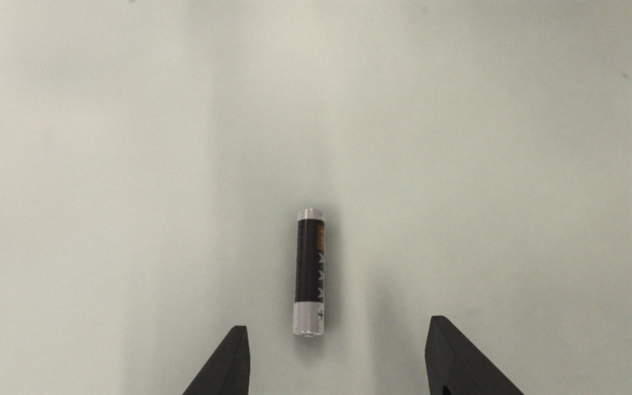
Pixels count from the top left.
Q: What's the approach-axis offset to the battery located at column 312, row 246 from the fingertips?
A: approximately 4.8 centimetres
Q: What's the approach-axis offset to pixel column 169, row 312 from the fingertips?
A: approximately 3.7 centimetres
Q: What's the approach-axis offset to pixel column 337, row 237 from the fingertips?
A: approximately 5.9 centimetres
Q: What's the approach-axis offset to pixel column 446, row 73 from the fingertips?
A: approximately 11.9 centimetres
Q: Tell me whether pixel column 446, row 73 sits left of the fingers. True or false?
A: false
